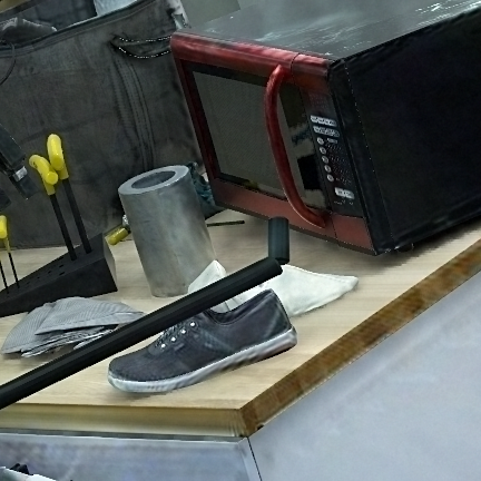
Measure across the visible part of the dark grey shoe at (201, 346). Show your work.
True span: about 23.7 cm
Edges: (108, 380), (288, 316)
Span in the image = sqrt((288 - 108)^2 + (380 - 316)^2) = 191 px
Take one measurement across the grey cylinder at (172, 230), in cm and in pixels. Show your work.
True span: about 9.9 cm
Edges: (134, 243), (204, 220)
Span in the image = sqrt((204 - 134)^2 + (243 - 220)^2) = 74 px
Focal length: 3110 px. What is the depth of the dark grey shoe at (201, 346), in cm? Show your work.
Depth = focal length * true span / span in the image = 3110 * 23.7 / 191 = 385.9 cm
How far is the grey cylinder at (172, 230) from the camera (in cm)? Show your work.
Depth = focal length * true span / span in the image = 3110 * 9.9 / 74 = 416.1 cm
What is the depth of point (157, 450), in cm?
384.0
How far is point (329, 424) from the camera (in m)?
3.859
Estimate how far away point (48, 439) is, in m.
3.970
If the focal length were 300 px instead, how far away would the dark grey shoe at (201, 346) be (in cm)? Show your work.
Depth = focal length * true span / span in the image = 300 * 23.7 / 191 = 37.2 cm
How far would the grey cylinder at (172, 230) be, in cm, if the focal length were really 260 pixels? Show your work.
Depth = focal length * true span / span in the image = 260 * 9.9 / 74 = 34.8 cm
